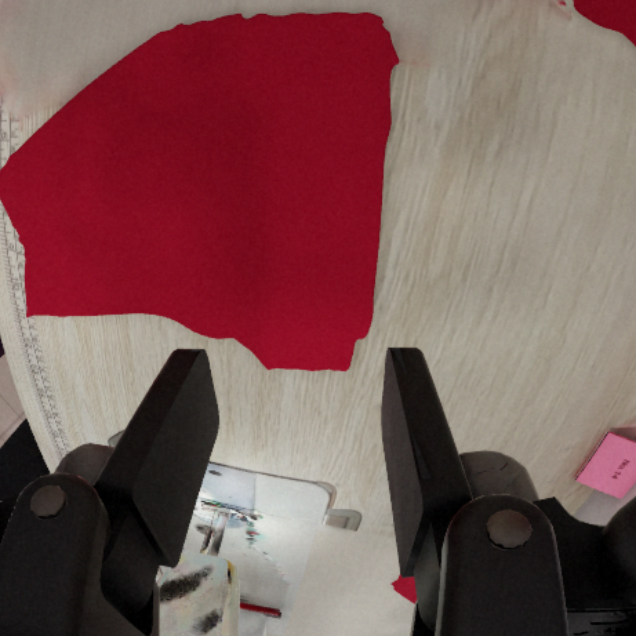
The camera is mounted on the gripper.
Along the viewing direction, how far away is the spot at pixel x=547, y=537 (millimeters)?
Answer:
32 mm.
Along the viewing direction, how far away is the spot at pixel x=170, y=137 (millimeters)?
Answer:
174 mm.
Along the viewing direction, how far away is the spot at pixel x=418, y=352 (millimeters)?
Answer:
71 mm.
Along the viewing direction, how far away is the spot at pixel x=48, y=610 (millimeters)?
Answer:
24 mm.
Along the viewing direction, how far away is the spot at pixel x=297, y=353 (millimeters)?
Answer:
227 mm.
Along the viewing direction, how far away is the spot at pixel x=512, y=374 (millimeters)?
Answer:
226 mm.
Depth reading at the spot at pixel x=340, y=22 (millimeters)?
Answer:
142 mm.
